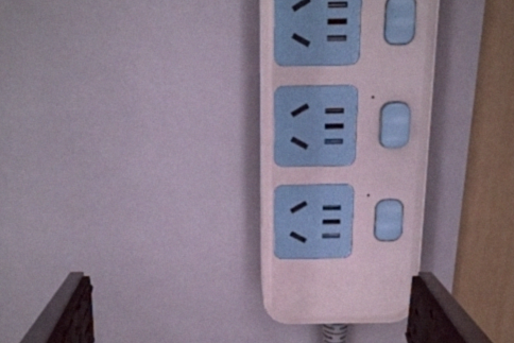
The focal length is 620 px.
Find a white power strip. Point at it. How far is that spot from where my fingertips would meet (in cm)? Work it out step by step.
Where the fingertips would meet: pixel (250, 308), depth ≈ 18.7 cm
White power strip: pixel (321, 108), depth ≈ 25.1 cm
Ahead = object depth - fingertip depth = 25.1 - 18.7 = 6.4 cm
Right of the fingertips ≈ 3.1 cm
Down from the fingertips ≈ -6.8 cm
Straight-line distance = sqrt(ahead^2 + right^2 + down^2) = sqrt(6.4^2 + 3.1^2 + (-6.8)^2) = 9.8 cm
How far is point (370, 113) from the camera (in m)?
0.252
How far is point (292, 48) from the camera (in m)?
0.245
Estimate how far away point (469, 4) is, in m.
0.267
